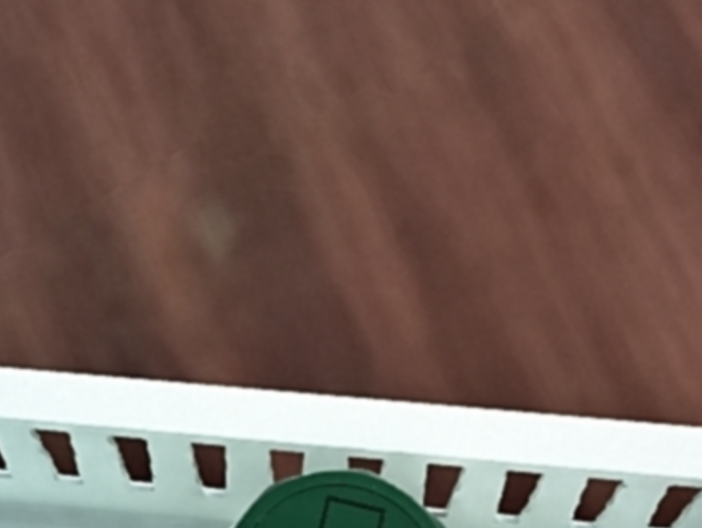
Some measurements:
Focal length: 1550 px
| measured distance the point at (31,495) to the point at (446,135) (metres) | 0.119 |
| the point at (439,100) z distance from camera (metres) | 0.350 |
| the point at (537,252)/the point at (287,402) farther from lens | point at (537,252) |
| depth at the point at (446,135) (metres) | 0.347 |
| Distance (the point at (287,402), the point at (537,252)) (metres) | 0.091 |
